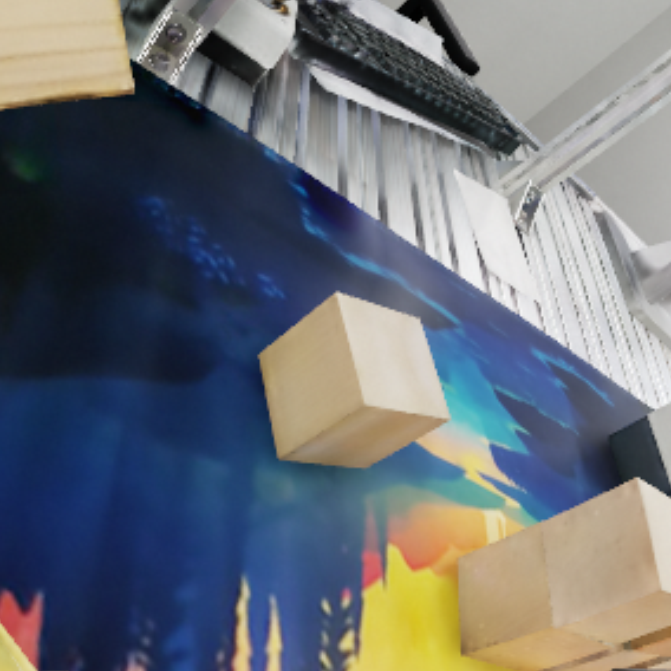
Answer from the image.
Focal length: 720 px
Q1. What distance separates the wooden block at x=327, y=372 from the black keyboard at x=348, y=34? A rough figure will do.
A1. 15 in.

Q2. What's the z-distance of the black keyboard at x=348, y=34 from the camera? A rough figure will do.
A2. 23 in.

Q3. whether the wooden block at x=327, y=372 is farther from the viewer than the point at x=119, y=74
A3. Yes.

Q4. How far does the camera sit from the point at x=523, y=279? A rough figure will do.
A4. 26 in.

